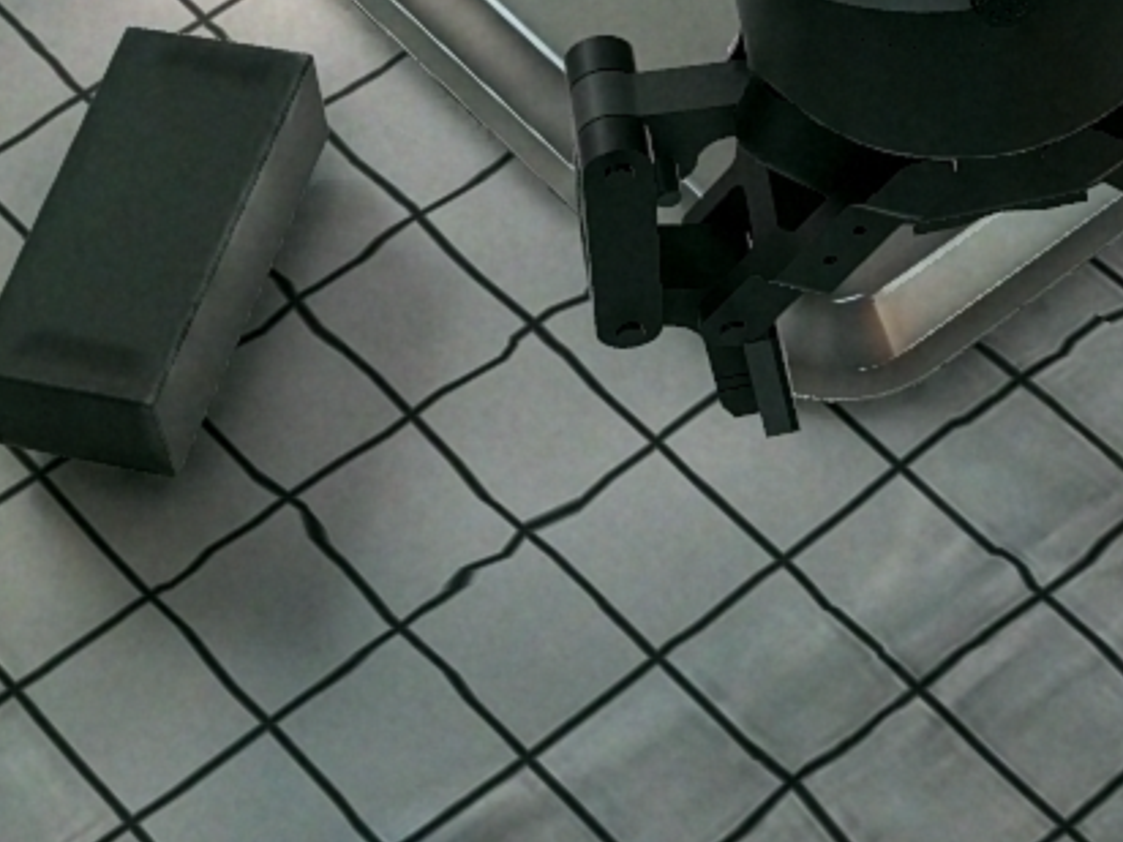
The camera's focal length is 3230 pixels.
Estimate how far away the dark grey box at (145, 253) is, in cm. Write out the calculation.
Real size ≈ 11.5 cm
Edges: (57, 454), (239, 43)
Size in the image = √((239 - 57)² + (454 - 43)²) = 449 px
Distance = focal length × real size / size in the image = 3230 × 11.5 / 449 = 82.7 cm
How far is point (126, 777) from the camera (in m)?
0.73
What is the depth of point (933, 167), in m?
0.53
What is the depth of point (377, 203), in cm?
82.8
